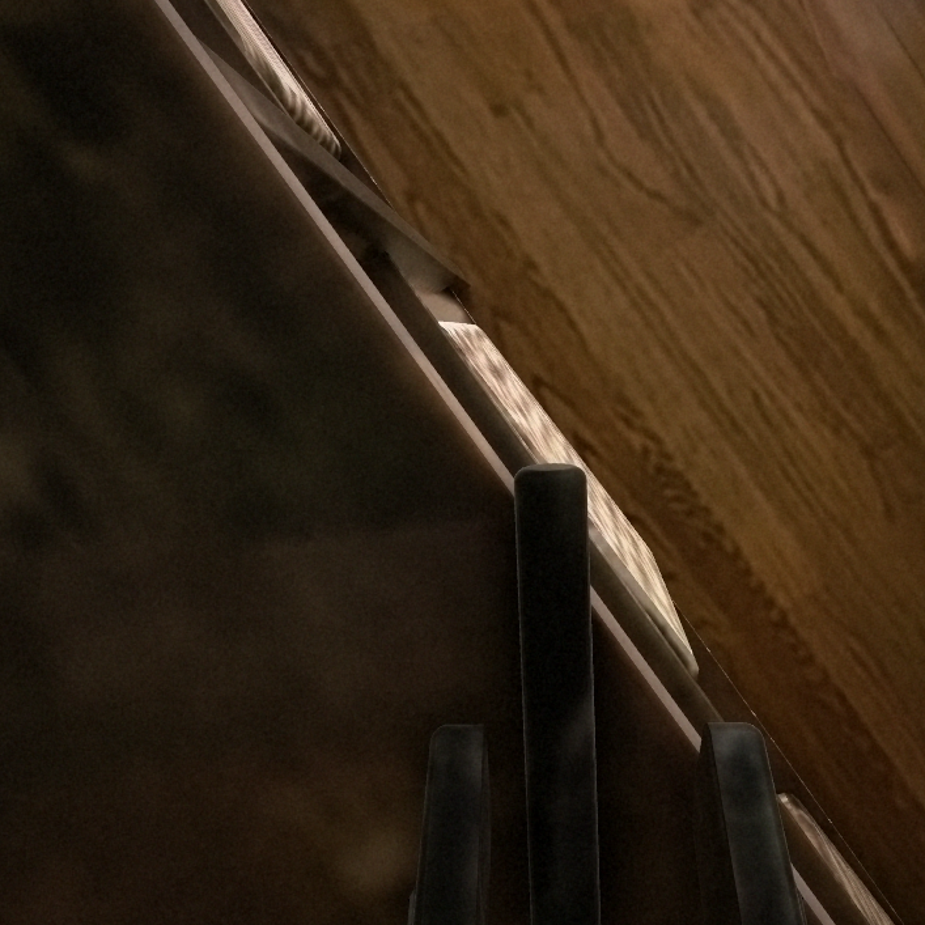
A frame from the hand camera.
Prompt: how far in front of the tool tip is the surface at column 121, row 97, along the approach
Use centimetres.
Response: 5.8

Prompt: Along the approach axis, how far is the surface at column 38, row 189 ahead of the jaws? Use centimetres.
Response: 5.2

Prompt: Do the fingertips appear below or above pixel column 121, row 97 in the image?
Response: below

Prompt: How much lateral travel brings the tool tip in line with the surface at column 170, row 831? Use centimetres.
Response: left: 6.3

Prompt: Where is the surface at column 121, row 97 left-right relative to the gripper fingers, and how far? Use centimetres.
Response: left: 6.5

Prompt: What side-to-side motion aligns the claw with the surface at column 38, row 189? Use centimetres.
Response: left: 7.7

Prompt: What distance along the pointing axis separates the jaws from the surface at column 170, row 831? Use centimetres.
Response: 0.5

